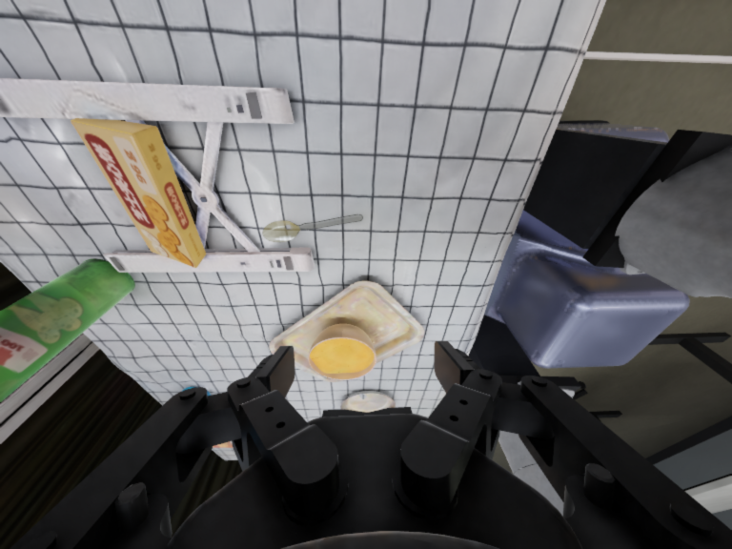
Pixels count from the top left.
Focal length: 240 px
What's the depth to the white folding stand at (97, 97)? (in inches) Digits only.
8.6
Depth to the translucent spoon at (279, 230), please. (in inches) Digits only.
12.4
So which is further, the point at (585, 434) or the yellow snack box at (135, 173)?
yellow snack box at (135, 173)
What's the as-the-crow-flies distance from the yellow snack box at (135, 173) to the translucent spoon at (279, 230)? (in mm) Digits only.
146
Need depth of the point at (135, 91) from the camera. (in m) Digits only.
0.217
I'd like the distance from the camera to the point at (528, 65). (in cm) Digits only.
22.4
